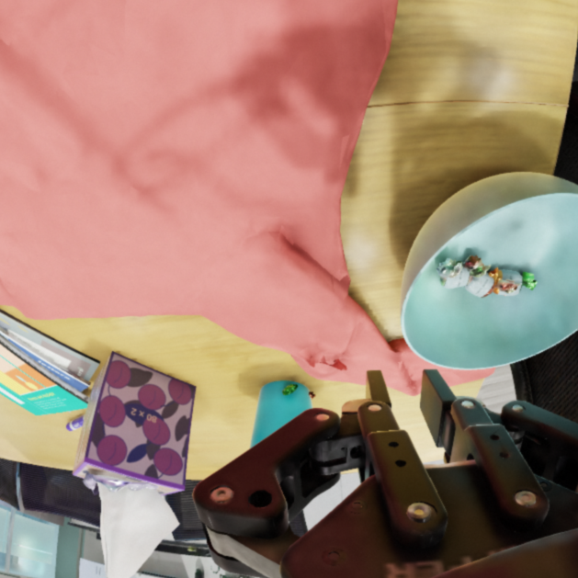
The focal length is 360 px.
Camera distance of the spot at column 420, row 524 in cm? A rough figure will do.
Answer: Roughly 6 cm
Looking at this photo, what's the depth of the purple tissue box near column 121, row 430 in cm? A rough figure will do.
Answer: Roughly 32 cm
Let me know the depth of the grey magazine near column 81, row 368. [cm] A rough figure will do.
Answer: Roughly 39 cm
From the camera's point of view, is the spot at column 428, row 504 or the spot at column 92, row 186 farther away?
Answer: The spot at column 92, row 186
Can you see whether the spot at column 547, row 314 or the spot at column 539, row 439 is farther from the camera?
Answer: The spot at column 547, row 314
